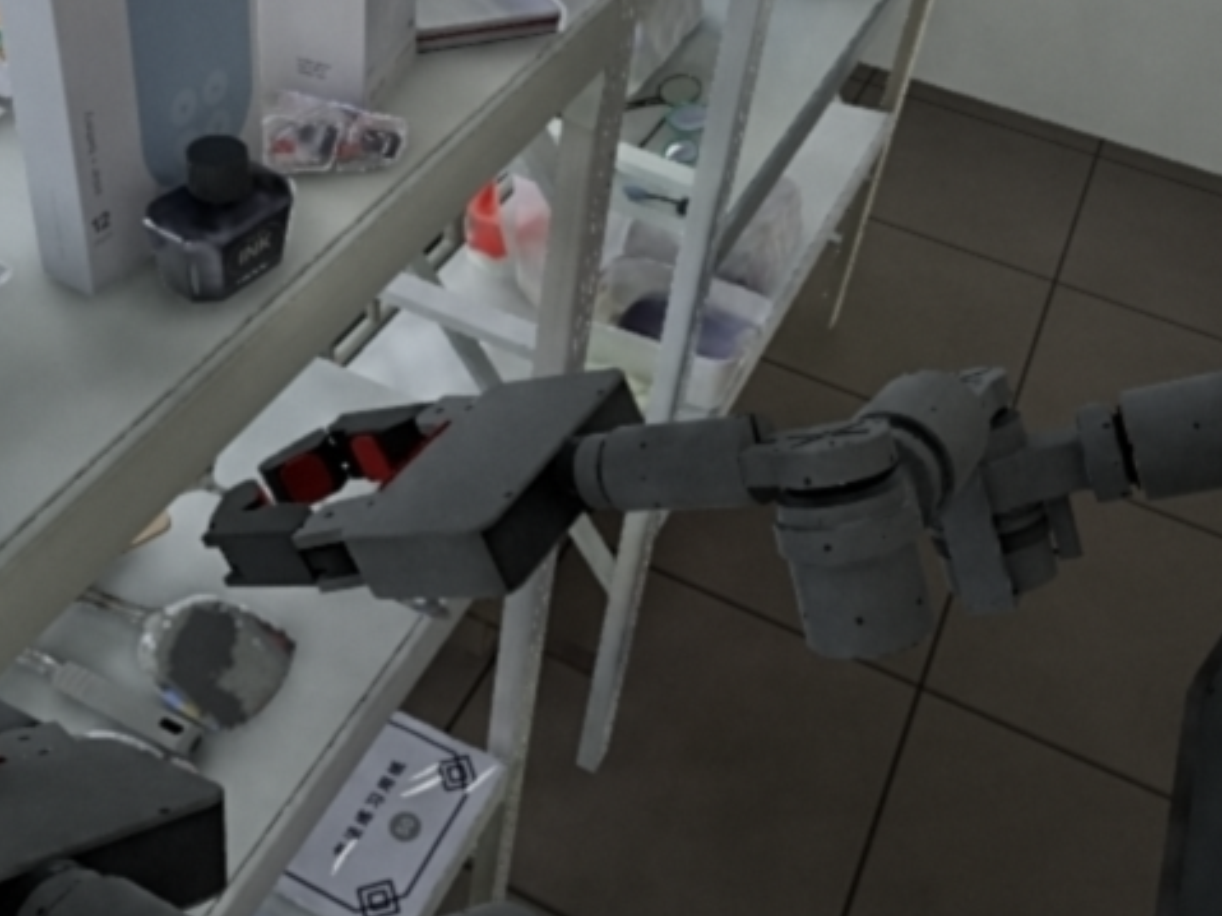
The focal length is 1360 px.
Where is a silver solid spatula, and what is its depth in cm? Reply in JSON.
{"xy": [215, 646], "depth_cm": 94.4}
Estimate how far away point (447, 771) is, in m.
1.422
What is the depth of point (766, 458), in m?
0.685
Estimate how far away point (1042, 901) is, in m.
1.872
